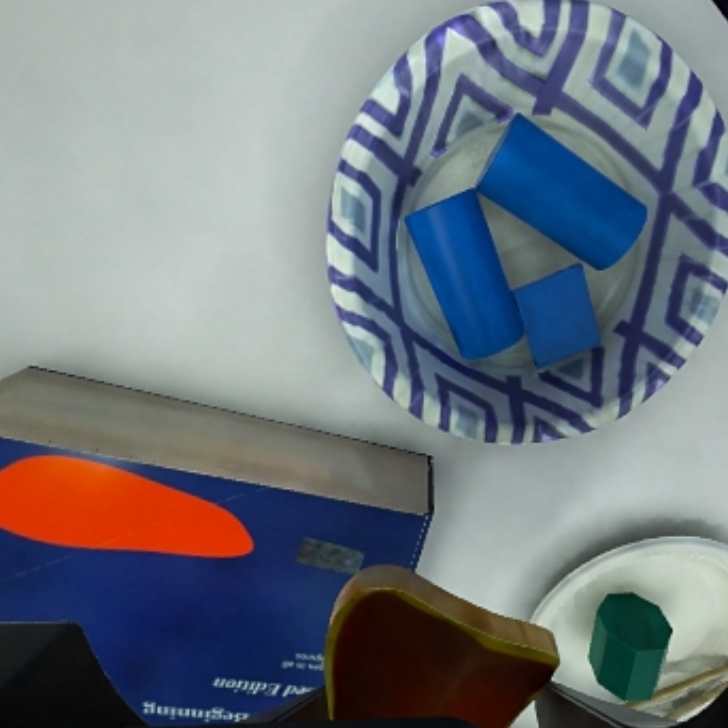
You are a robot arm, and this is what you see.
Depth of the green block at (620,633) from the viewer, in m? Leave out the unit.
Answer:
0.200
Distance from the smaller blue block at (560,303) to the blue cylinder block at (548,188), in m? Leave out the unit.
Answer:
0.044
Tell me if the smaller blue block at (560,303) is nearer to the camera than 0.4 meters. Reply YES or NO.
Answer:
YES.
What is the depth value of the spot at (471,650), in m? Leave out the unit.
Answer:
0.113
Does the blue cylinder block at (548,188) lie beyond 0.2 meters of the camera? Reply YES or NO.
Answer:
NO.
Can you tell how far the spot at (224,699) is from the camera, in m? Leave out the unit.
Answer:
0.221
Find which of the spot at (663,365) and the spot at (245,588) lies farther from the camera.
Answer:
spot at (245,588)
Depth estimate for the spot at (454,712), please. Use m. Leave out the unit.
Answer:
0.118
